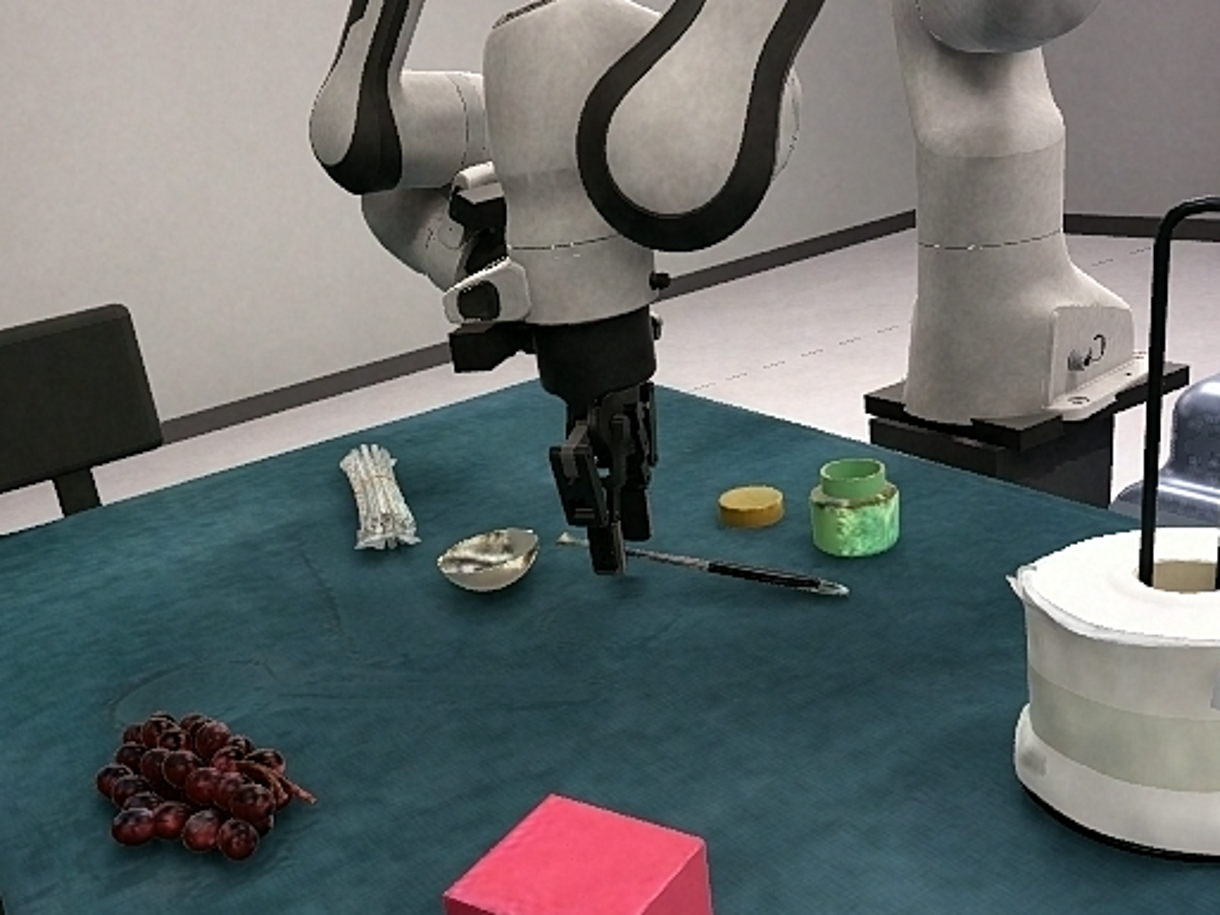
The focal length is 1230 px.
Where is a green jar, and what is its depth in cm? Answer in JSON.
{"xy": [852, 528], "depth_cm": 81.7}
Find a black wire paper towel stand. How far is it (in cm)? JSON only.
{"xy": [1159, 253], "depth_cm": 46.5}
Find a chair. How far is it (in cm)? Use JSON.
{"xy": [17, 398], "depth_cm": 154.7}
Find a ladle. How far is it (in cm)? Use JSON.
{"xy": [491, 557], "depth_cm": 89.9}
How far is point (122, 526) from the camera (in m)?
1.129
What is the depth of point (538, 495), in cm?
103.4
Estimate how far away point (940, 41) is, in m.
0.944
